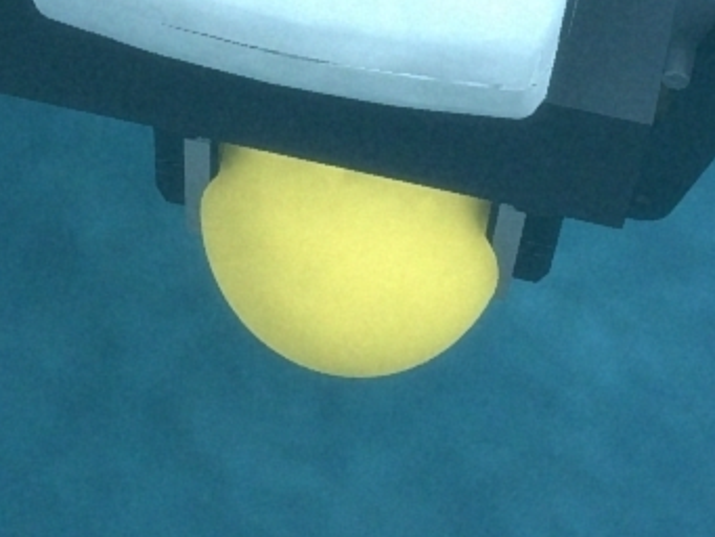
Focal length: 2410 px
Q: Estimate the true distance between the spot at (x=76, y=13) and the spot at (x=131, y=317).
a) 487 mm
b) 265 mm
c) 1648 mm
d) 896 mm
A: b
Q: Estimate the true distance between the spot at (x=577, y=137) and the spot at (x=290, y=68).
a) 20 mm
b) 40 mm
A: b
Q: Estimate the true distance between the spot at (x=577, y=244) and the spot at (x=365, y=162).
a) 457 mm
b) 247 mm
A: b
Q: Please tell me the depth of the spot at (x=577, y=137) as seen from the camera.
a) 298 mm
b) 180 mm
A: a
Q: which of the spot at (x=502, y=342) and the spot at (x=290, y=68) does the camera see from farther away
a) the spot at (x=290, y=68)
b) the spot at (x=502, y=342)
A: b
Q: How far into the scene is the spot at (x=76, y=13), counting from the camera?
a) 1226 mm
b) 284 mm
c) 752 mm
d) 462 mm
A: b
Q: Give the depth of the spot at (x=131, y=317) relative to the camera.
a) 87 mm
b) 295 mm
c) 544 mm
d) 160 mm
A: c
